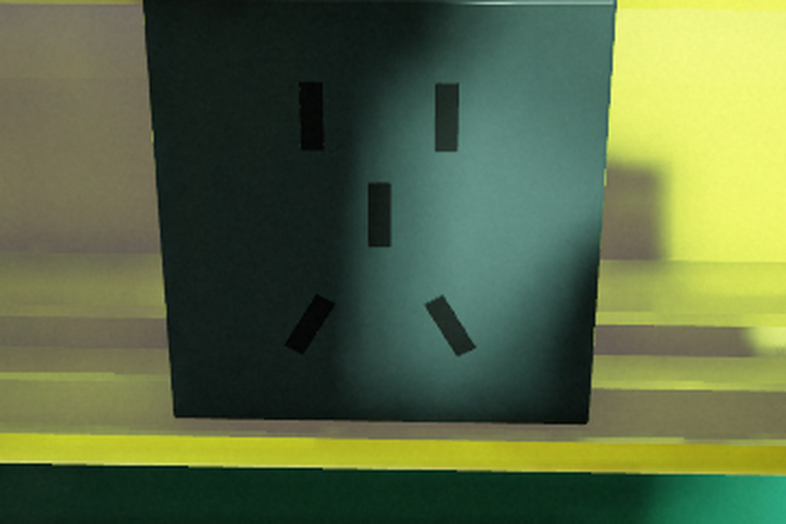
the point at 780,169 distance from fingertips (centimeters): 8.9
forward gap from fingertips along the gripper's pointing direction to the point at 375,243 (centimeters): 2.3
